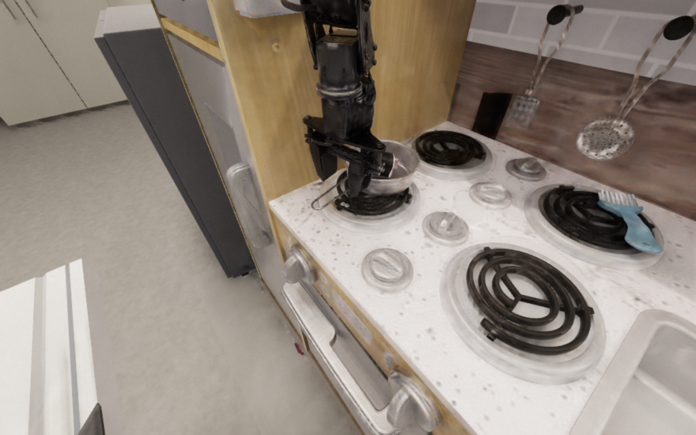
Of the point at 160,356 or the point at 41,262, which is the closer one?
the point at 160,356

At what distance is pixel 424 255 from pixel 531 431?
0.159 metres

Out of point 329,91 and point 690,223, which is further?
point 690,223

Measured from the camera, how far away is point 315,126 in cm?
27.8

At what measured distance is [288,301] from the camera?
0.407m

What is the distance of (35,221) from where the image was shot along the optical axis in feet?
4.081

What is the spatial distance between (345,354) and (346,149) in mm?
371

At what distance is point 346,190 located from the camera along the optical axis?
0.314m

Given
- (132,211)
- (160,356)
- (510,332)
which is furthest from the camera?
(132,211)

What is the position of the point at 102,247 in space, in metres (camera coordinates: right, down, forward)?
(-1.006, 0.121, 1.129)

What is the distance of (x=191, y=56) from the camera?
14.46 inches

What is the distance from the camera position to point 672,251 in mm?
298

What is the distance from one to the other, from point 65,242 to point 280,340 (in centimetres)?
105.5

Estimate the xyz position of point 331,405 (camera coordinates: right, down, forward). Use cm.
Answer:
(-4.4, 49.2, 72.0)

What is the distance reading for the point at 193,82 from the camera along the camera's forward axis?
428mm

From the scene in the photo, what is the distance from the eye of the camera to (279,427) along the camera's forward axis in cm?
68.8

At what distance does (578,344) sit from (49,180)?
2206 millimetres
